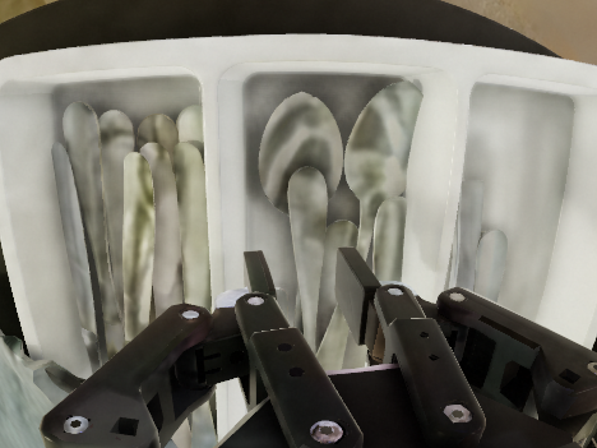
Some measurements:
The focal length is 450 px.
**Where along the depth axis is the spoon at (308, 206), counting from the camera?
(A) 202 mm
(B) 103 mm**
A

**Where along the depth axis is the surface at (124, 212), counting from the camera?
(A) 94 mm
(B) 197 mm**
B

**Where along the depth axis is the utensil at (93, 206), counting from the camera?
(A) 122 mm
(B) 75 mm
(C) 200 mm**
C

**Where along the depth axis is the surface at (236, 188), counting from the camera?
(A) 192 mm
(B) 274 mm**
A

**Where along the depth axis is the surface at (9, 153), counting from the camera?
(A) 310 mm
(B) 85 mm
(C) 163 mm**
C

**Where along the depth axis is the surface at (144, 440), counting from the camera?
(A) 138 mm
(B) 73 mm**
B

